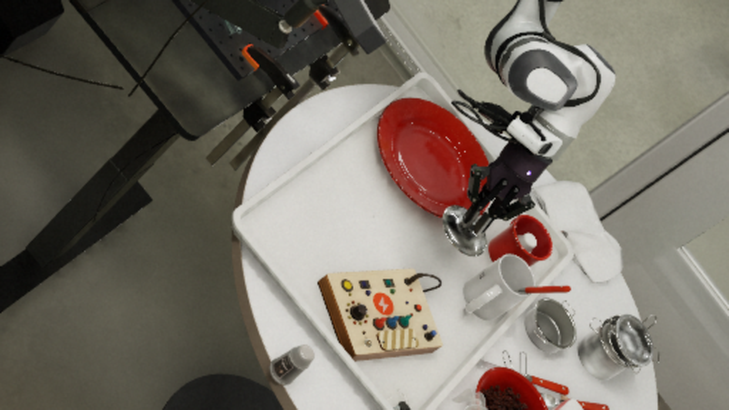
depth reading for the point at (36, 387) (metres): 3.04
the wooden switch board @ (368, 302) observed depth (metres): 2.57
the white mug @ (489, 298) depth estimate (metres): 2.68
nearer item, the grey container @ (288, 373) vs the white towel @ (577, 221): grey container
